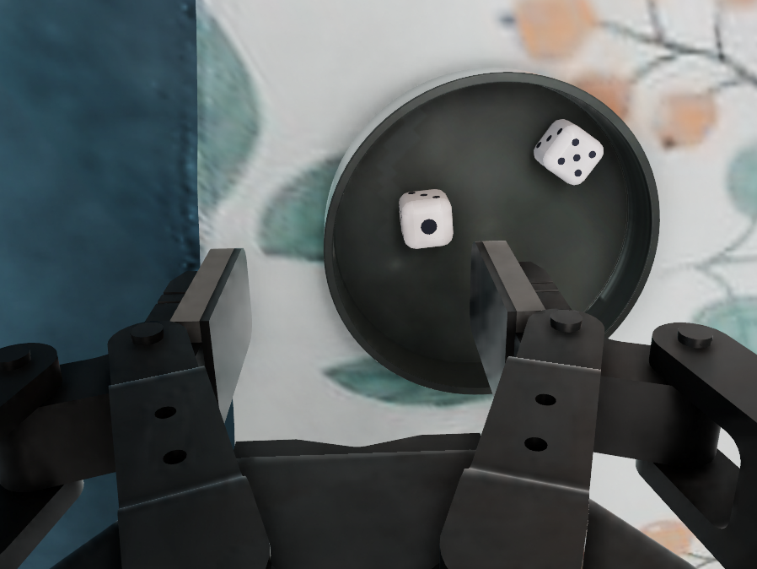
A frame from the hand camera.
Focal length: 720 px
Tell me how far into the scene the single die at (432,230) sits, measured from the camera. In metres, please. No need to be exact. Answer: 0.17 m
